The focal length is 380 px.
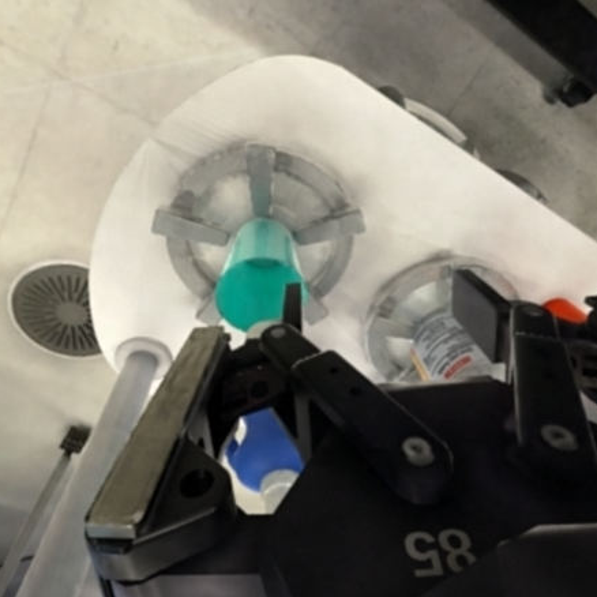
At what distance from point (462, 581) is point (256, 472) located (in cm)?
22.8

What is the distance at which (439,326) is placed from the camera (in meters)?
0.29

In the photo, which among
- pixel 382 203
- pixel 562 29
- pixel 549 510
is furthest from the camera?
pixel 562 29

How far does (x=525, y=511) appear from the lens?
0.228ft

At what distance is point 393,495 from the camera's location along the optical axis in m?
0.07

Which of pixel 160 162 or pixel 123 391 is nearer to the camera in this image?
pixel 160 162

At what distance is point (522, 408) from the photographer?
81 mm

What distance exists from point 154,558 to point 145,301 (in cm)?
25.0

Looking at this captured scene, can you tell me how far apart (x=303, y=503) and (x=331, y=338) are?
0.846ft

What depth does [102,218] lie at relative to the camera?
0.26 m

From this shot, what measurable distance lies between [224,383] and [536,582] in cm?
8.7

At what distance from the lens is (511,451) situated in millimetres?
80

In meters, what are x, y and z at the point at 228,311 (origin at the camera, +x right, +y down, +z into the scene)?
(-0.039, 0.002, 0.220)

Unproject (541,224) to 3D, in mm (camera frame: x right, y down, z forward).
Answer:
(187, -62, 284)

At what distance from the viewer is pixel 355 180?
255mm

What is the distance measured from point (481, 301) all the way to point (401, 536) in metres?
0.09

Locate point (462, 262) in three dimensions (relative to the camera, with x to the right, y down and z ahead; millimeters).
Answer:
(119, -31, 274)

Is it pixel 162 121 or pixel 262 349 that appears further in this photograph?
pixel 162 121

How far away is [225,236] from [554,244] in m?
0.26

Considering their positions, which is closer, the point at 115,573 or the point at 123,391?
the point at 115,573

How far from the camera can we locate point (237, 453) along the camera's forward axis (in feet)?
0.87

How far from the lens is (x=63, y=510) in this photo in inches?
8.91

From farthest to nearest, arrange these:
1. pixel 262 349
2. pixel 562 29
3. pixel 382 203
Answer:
pixel 562 29 > pixel 382 203 > pixel 262 349
